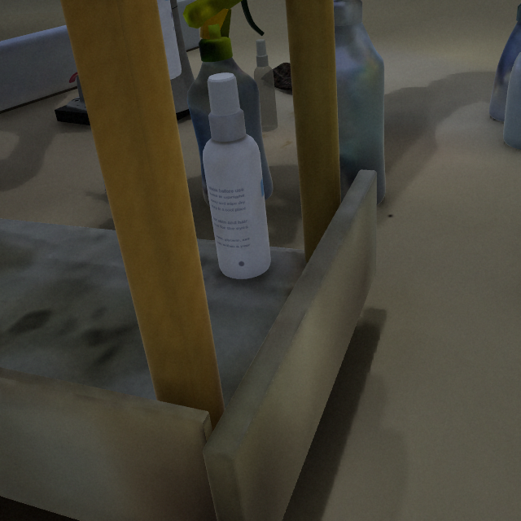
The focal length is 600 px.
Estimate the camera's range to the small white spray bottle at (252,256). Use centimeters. 40.7
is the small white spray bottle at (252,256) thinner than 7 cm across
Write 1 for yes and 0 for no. 1
